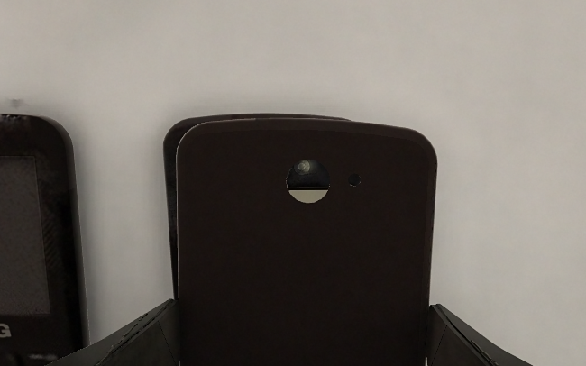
| farthest of the spot at (368, 290) and the spot at (315, 170) | the spot at (315, 170) |
| the spot at (422, 282) camera depth | 14.0 centimetres |
| the spot at (297, 237) distance from viewpoint | 14.0 centimetres |
| the spot at (183, 236) depth estimate | 14.2 centimetres |
